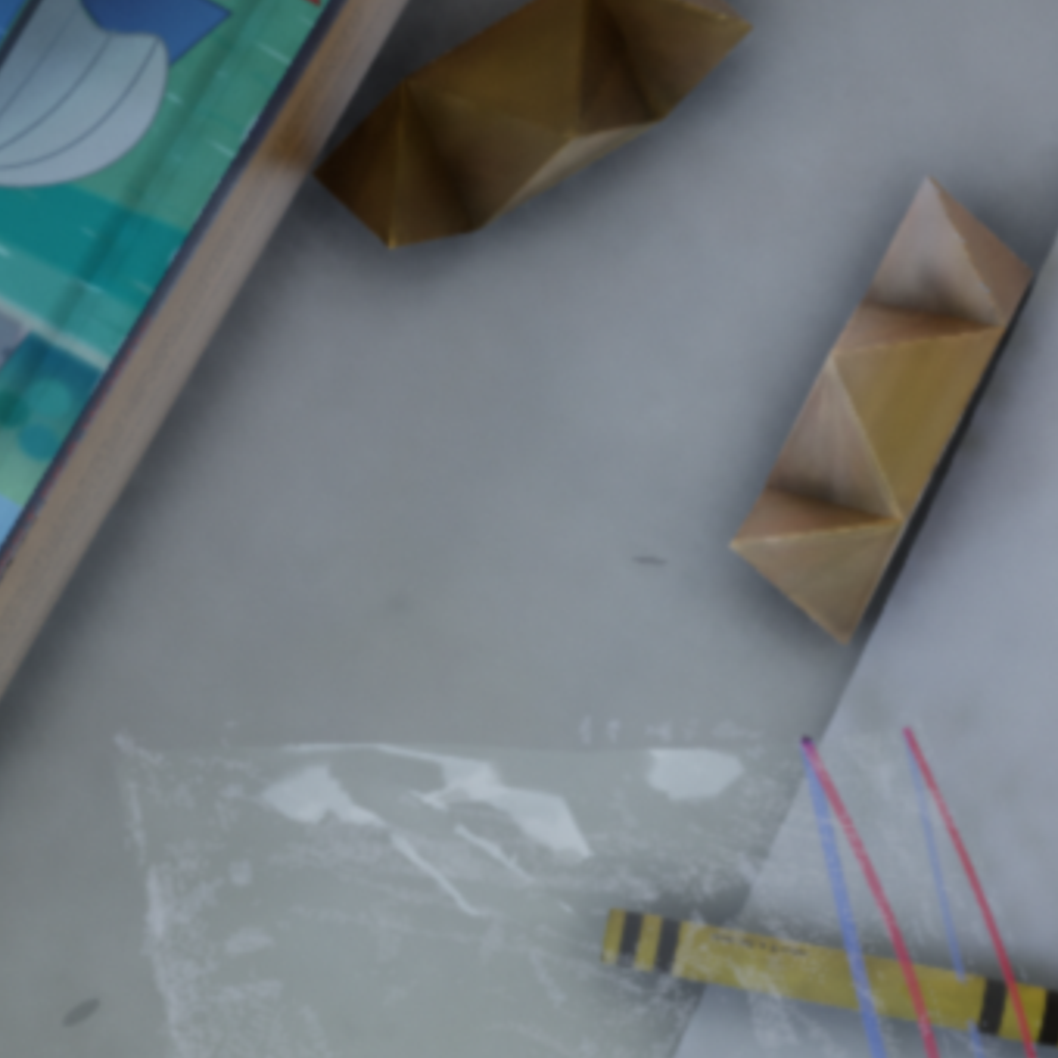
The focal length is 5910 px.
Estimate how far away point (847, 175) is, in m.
0.881
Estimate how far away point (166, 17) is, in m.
0.823
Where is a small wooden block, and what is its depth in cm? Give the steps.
Position in the image: (894, 434)
Edges: (788, 596), (976, 219)
Size in the image = √((976 − 788)² + (596 − 219)²) = 421 px
Physical size ≈ 6.2 cm
Distance from the camera = focal length × physical size / size in the image = 5910 × 6.2 / 421 = 87.0 cm
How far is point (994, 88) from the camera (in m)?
0.883
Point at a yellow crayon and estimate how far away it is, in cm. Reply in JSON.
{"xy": [1056, 1009], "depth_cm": 84.5}
